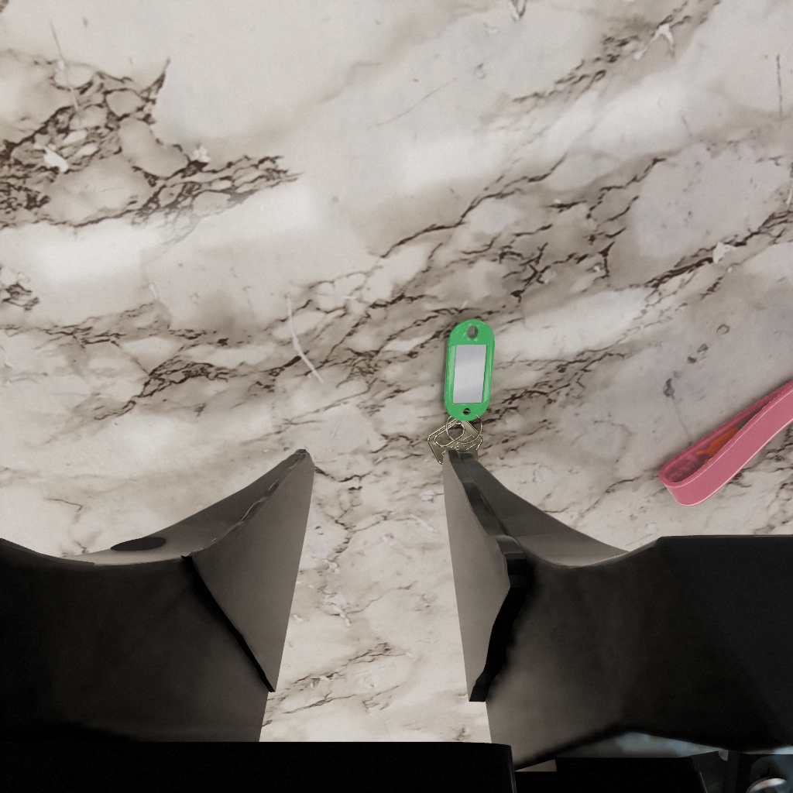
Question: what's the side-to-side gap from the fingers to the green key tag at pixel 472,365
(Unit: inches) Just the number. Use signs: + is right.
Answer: 1.6

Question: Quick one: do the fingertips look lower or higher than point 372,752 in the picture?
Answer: Higher

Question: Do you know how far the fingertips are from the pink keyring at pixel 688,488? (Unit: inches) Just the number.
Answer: 7.1

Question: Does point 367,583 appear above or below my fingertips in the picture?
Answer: Below

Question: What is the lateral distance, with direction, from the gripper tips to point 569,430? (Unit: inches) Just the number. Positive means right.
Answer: 3.7

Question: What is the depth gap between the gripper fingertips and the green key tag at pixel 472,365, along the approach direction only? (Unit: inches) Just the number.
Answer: 2.9

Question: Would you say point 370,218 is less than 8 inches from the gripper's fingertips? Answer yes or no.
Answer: Yes

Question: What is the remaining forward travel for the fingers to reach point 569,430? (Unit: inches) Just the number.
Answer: 2.4

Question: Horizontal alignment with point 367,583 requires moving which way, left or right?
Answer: left

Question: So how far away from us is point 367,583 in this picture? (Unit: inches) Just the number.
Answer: 10.4

